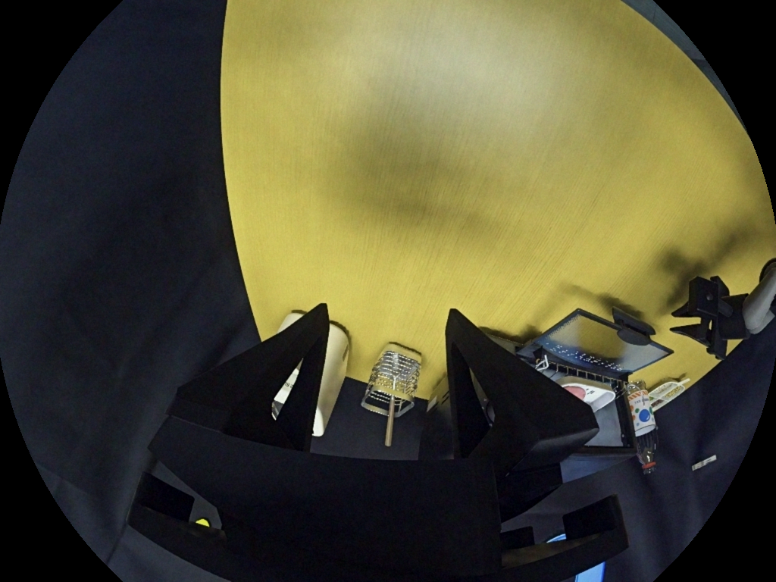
Prompt: fingertips—the silver wire basket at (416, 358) distance? (Unit: centimeters)
Response: Approx. 37.4 cm.

Prompt: Lateral offset, tool tip to point (502, 199)? (Unit: centimeters)
Response: Right: 12.1 cm.

Prompt: Fingertips to point (235, 183): how far? (Unit: centimeters)
Response: Approx. 34.5 cm.

Prompt: What's the left-right separation from the fingertips to point (507, 43)? (Unit: centimeters)
Response: Right: 10.4 cm.

Prompt: Robot self-check: advance 10 cm in gripper direction; still short of point (507, 43)?
Response: Yep.

Prompt: camera to point (502, 199) distance pls
(Unit: centimeters)
Response: Approx. 27.0 cm.

